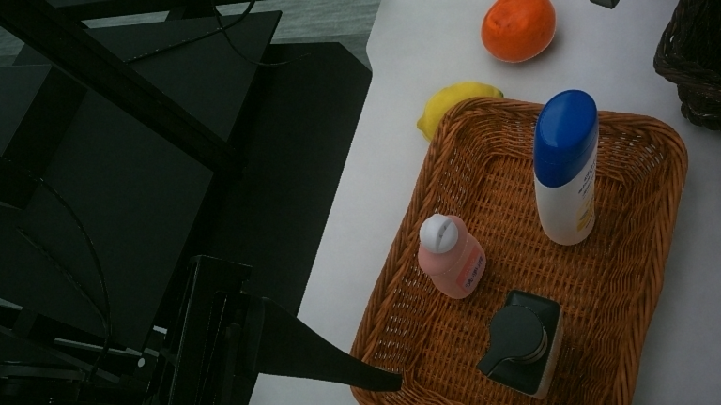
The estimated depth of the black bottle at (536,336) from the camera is 29.1 cm.
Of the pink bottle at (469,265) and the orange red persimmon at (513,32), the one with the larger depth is the orange red persimmon.
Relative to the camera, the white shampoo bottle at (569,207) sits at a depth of 34.8 cm.
